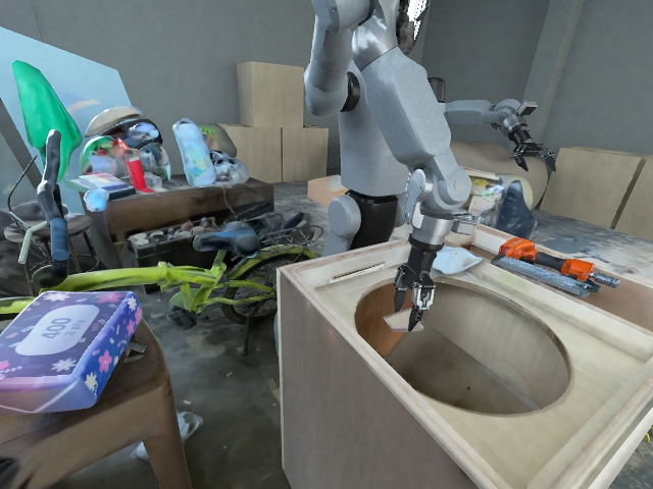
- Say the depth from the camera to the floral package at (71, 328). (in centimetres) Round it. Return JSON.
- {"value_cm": 65}
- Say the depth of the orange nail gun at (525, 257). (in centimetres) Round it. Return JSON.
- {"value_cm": 82}
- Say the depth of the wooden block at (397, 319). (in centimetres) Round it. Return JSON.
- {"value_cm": 69}
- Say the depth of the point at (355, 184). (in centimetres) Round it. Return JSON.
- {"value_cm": 99}
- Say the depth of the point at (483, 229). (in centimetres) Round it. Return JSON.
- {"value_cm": 104}
